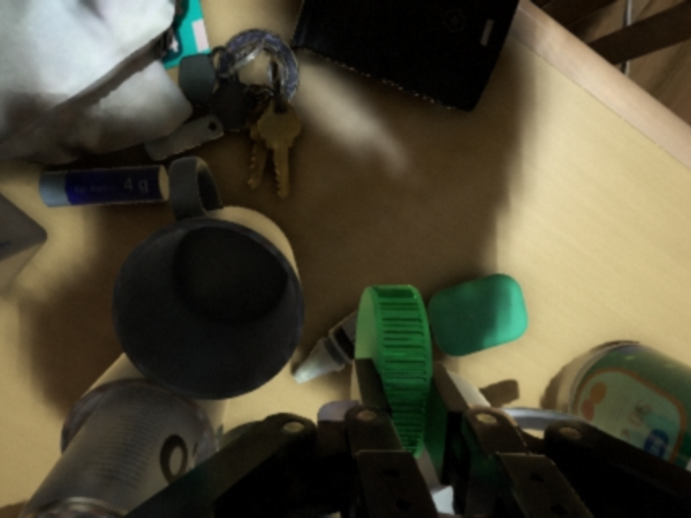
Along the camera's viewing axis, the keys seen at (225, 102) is 29.0 centimetres out.
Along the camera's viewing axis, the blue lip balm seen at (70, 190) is 28.3 centimetres out.
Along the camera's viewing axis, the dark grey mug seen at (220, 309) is 32.1 centimetres out.
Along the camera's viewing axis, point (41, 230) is 30.0 centimetres out.
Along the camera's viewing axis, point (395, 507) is 8.6 centimetres out.
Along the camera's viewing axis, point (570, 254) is 33.8 centimetres out.
